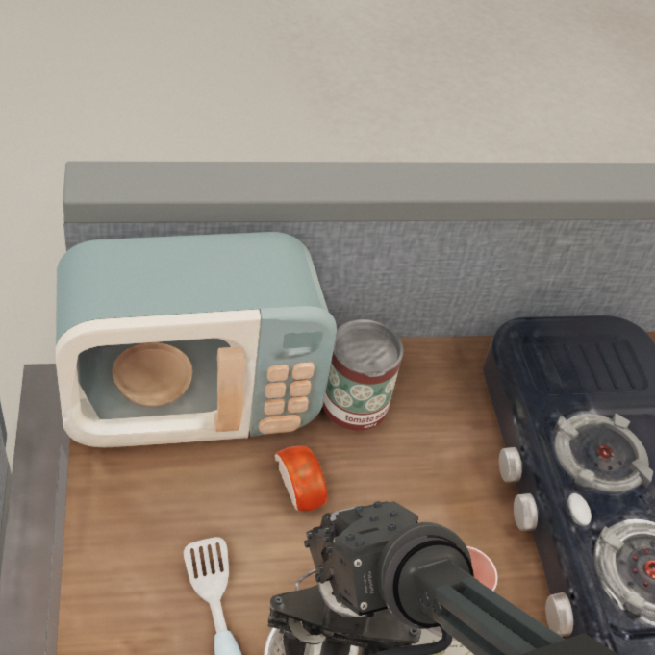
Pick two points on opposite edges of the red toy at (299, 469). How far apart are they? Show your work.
True span: about 5.6 cm
Endpoints: (291, 447), (315, 508)
Span in pixels = sqrt((315 - 291)^2 + (508 - 447)^2) = 66 px
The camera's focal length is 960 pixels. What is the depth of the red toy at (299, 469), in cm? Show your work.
Distance from the camera = focal length * true span / span in pixels = 960 * 5.6 / 66 = 81.5 cm
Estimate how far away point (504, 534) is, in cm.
79.1
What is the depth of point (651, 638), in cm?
68.8
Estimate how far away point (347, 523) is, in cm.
53.2
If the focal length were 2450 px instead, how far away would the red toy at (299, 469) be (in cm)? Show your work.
Distance from the camera = focal length * true span / span in pixels = 2450 * 5.6 / 66 = 207.9 cm
